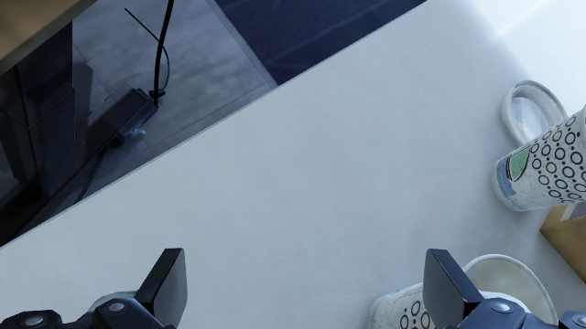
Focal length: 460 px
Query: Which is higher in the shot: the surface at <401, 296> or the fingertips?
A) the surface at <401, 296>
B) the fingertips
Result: B)
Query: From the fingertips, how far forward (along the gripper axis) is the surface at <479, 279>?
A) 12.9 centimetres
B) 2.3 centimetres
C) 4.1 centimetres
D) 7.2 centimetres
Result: A)
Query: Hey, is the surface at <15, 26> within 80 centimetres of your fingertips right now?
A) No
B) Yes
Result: B)
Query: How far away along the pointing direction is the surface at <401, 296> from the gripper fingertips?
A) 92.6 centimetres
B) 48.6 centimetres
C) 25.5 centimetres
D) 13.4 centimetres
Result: D)
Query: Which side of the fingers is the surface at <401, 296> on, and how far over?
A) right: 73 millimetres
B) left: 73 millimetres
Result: A)
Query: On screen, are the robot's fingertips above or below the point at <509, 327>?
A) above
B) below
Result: A)
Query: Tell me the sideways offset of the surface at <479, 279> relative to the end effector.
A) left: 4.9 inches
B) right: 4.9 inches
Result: B)
